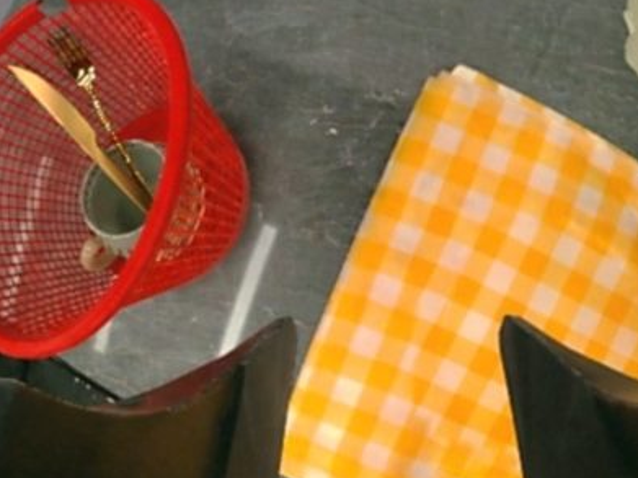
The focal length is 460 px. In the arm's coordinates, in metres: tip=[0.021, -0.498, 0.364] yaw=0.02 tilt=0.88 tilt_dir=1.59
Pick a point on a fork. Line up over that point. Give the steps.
Fork: at (84, 72)
Going straight down, the gripper lands at: (401, 287)
Error right in the image ~ -0.243 m
Error up in the image ~ 0.180 m
Image right, in the arm's axes = (cos(yaw), sin(yaw)) = (cos(0.02), sin(0.02)) = (1.000, 0.020)
Image up, in the arm's axes = (-sin(yaw), cos(yaw)) = (-0.020, 1.000)
Move = error right * image right + error up * image up = -0.243 * (1.000, 0.020) + 0.180 * (-0.020, 1.000) = (-0.247, 0.175) m
Goal = tip + move = (0.021, -0.498) + (-0.247, 0.175) = (-0.226, -0.323) m
Length of the move = sqrt((-0.247)**2 + 0.175**2) = 0.303 m
Lined up to begin with (within 0.02 m)? 0.303 >= 0.02, so no
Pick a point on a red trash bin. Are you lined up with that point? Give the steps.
Red trash bin: at (188, 108)
Going straight down, the gripper lands at: (401, 287)
Error right in the image ~ -0.108 m
Error up in the image ~ 0.102 m
Image right, in the arm's axes = (cos(yaw), sin(yaw)) = (cos(0.02), sin(0.02)) = (1.000, 0.020)
Image up, in the arm's axes = (-sin(yaw), cos(yaw)) = (-0.020, 1.000)
Move = error right * image right + error up * image up = -0.108 * (1.000, 0.020) + 0.102 * (-0.020, 1.000) = (-0.110, 0.100) m
Goal = tip + move = (0.021, -0.498) + (-0.110, 0.100) = (-0.089, -0.398) m
Length of the move = sqrt((-0.110)**2 + 0.100**2) = 0.149 m
Lined up (within 0.02 m)? 0.149 >= 0.02, so no
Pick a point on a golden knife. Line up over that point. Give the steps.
Golden knife: at (51, 93)
Going straight down, the gripper lands at: (401, 287)
Error right in the image ~ -0.272 m
Error up in the image ~ 0.165 m
Image right, in the arm's axes = (cos(yaw), sin(yaw)) = (cos(0.02), sin(0.02)) = (1.000, 0.020)
Image up, in the arm's axes = (-sin(yaw), cos(yaw)) = (-0.020, 1.000)
Move = error right * image right + error up * image up = -0.272 * (1.000, 0.020) + 0.165 * (-0.020, 1.000) = (-0.275, 0.160) m
Goal = tip + move = (0.021, -0.498) + (-0.275, 0.160) = (-0.254, -0.338) m
Length of the move = sqrt((-0.275)**2 + 0.160**2) = 0.318 m
Lined up to begin with (within 0.02 m)? 0.318 >= 0.02, so no
